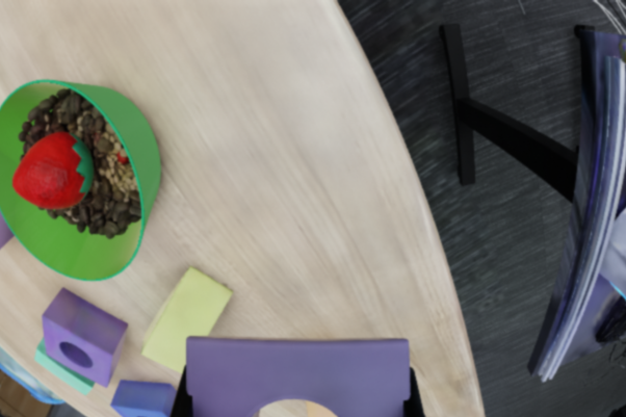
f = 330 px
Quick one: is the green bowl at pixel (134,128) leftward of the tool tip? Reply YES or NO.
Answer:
YES.
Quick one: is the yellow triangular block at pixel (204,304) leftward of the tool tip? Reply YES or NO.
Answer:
YES.
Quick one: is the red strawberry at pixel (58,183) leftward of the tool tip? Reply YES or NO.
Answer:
YES.
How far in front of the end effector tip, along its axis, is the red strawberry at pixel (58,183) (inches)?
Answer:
The red strawberry at pixel (58,183): 2.0 in.
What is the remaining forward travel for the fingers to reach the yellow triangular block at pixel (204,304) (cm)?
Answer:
The yellow triangular block at pixel (204,304): 7.9 cm.
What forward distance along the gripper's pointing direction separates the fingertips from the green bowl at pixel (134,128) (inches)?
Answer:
2.8 in more.
